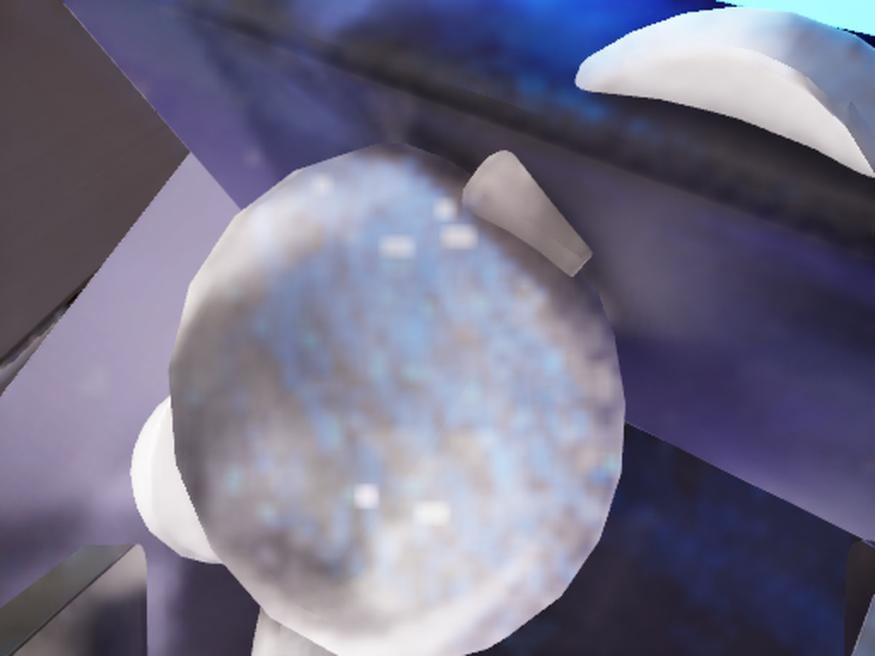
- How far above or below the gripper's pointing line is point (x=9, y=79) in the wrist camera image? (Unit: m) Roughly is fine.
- It's 0.08 metres up.
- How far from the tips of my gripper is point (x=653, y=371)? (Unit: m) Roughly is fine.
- approx 0.04 metres
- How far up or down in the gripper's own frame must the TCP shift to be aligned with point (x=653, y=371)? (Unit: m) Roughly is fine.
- The gripper should go 0.03 metres up.
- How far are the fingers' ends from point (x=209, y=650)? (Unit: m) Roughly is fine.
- I'd put it at 0.08 metres.
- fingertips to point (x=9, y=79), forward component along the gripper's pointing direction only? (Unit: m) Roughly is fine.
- I'd say 0.08 metres.
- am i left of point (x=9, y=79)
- nope
